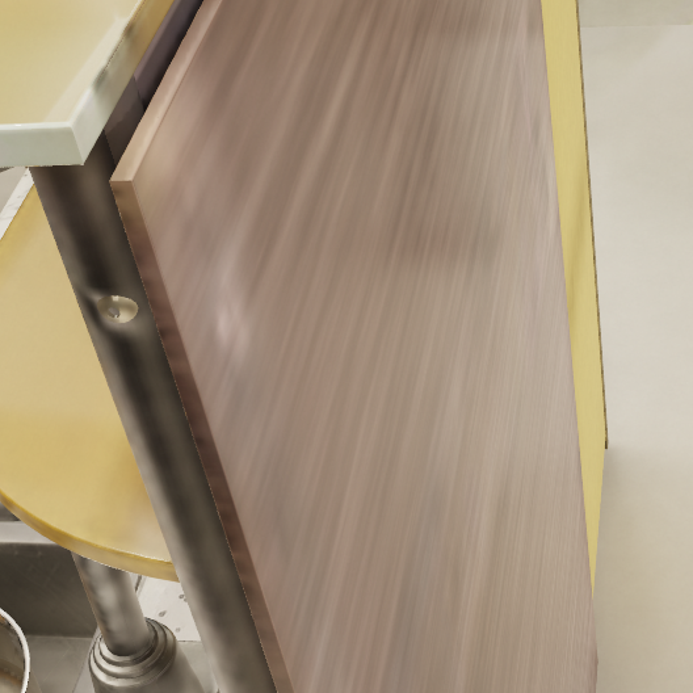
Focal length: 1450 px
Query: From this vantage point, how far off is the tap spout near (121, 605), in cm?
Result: 59.5 centimetres
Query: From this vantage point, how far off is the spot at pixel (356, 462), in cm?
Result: 43.9 centimetres
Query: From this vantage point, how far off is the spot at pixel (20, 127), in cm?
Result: 26.8 centimetres
